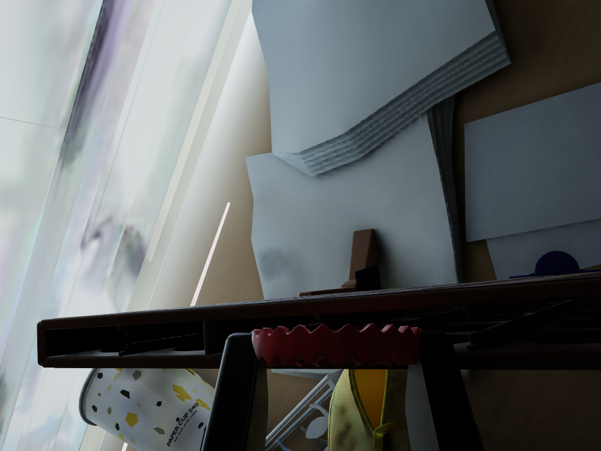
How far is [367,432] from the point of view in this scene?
0.325m

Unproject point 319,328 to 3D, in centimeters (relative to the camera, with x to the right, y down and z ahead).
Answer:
(0.3, 1.7, 9.2)

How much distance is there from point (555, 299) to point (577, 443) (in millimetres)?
271

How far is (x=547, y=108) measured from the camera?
330mm

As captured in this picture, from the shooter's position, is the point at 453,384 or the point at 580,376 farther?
the point at 580,376

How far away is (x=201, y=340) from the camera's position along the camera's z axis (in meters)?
0.192

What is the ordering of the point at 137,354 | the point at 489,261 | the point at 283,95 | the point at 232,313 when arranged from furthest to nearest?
the point at 283,95 > the point at 489,261 > the point at 137,354 > the point at 232,313

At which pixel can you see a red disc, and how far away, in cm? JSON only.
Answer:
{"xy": [283, 349], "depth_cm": 9.4}

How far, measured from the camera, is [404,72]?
0.355 meters

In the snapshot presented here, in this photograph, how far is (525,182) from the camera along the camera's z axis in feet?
1.100

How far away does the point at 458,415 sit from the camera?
8.5 cm

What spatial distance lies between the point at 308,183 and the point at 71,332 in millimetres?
255

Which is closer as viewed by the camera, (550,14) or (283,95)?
(550,14)

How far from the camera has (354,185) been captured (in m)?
0.400

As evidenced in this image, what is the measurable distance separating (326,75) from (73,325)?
0.905 feet

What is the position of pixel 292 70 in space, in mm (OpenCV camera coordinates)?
(-6, -117, 430)

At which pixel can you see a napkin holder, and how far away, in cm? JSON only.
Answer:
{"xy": [316, 430], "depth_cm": 37.3}

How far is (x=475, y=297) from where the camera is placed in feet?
0.352

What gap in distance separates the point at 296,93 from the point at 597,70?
0.203 metres
